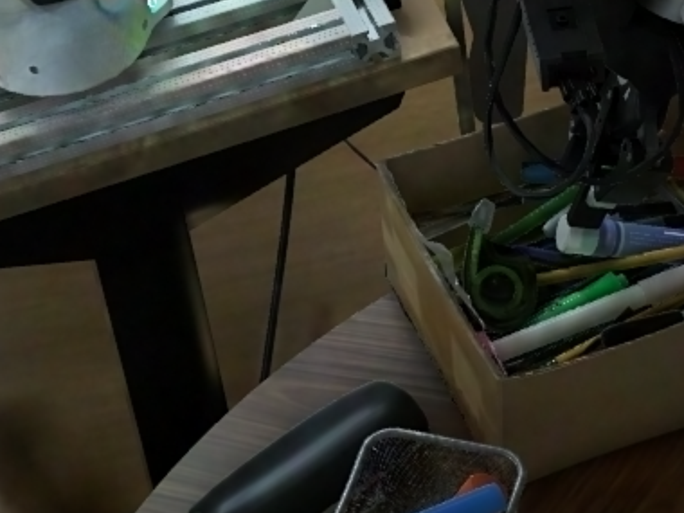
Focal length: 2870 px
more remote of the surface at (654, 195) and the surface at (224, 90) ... the surface at (224, 90)
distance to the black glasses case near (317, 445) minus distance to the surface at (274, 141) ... -0.6 m
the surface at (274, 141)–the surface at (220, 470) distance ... 0.6 m
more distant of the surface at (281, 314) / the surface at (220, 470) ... the surface at (281, 314)
